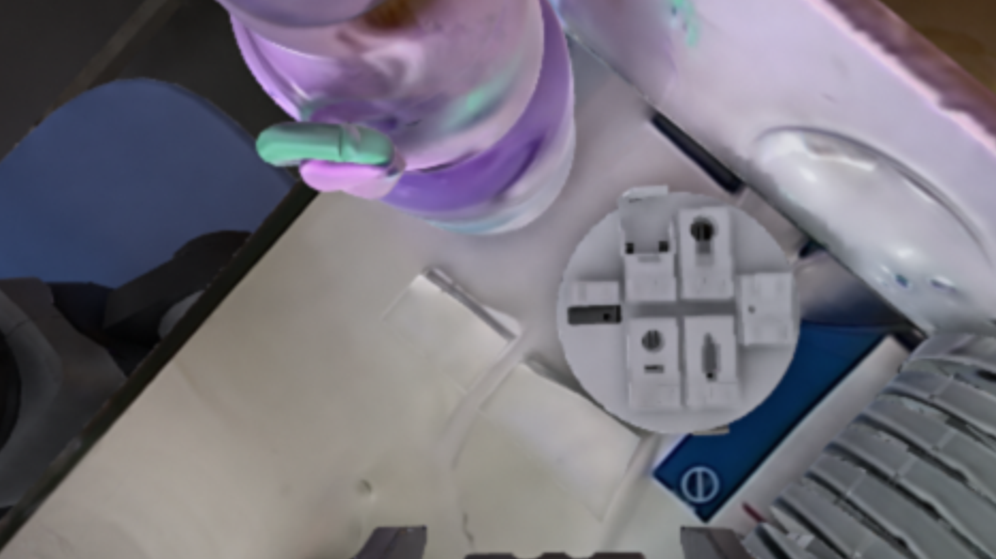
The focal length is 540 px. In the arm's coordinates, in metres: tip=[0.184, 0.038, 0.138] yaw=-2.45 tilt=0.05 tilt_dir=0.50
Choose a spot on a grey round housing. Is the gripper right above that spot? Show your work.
Grey round housing: pixel (726, 295)
Spot straight below the gripper: (562, 455)
Offset right in the image ≈ 0.070 m
Offset up in the image ≈ 0.078 m
Image right, in the arm's axes = (cos(yaw), sin(yaw)) = (cos(-2.45), sin(-2.45)) = (-0.770, -0.638)
Image up, in the arm's axes = (-sin(yaw), cos(yaw)) = (0.638, -0.770)
Move = offset right × image right + offset up × image up = 0.070 × (-0.770, -0.638) + 0.078 × (0.638, -0.770) = (-0.004, -0.105) m
Goal = tip + move = (0.184, 0.038) + (-0.004, -0.105) = (0.180, -0.067) m
Length of the move = √((-0.004)² + (-0.105)²) = 0.105 m
Lined up (within 0.02 m)? 0.105 ≥ 0.02, so no
